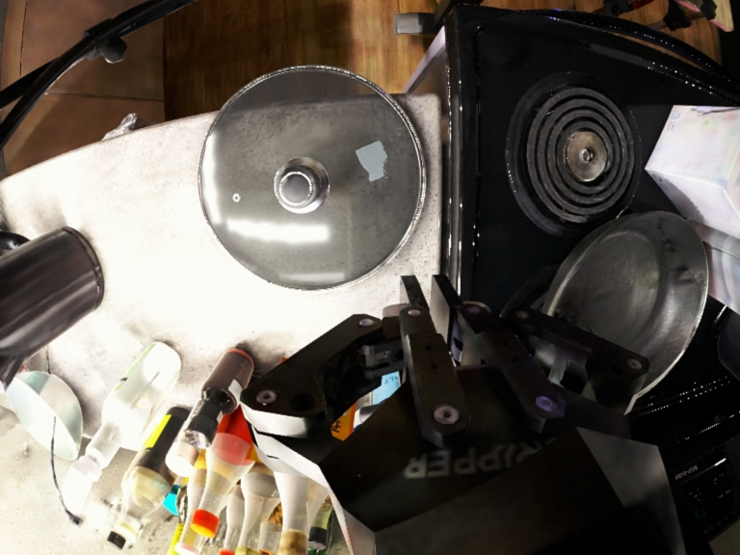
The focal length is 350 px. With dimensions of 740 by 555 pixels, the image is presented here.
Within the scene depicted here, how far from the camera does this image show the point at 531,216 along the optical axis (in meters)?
0.336

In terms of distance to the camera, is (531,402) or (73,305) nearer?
(531,402)

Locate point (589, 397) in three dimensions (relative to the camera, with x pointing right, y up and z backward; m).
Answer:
(0.071, -0.039, -0.092)

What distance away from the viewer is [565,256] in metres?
0.358

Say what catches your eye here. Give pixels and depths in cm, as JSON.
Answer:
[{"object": "clear spray bottle", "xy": [143, 384], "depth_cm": 37.6}]

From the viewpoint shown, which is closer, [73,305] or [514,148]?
[514,148]

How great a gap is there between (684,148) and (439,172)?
29.8cm

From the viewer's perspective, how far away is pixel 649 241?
1.079 feet

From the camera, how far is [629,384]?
8.1cm

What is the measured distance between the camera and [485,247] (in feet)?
1.162

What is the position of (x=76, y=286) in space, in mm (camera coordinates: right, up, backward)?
(-404, -13, -357)

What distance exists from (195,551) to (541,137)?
0.590 m

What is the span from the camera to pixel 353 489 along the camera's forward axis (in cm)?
6.4

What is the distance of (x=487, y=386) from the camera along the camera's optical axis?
90mm

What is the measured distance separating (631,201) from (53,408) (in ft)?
3.182

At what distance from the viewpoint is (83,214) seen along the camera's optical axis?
1.251ft

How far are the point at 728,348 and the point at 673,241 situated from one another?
0.307m
